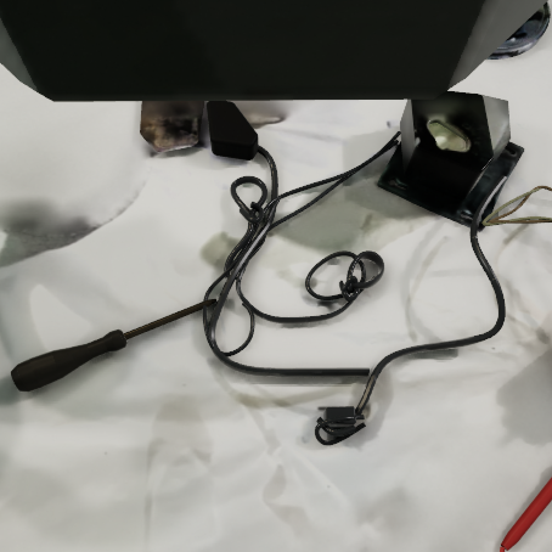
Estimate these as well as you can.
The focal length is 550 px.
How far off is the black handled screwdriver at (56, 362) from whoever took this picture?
About 39.9 cm.
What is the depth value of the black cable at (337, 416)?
About 39.3 cm.
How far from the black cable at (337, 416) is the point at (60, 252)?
About 26.8 cm.
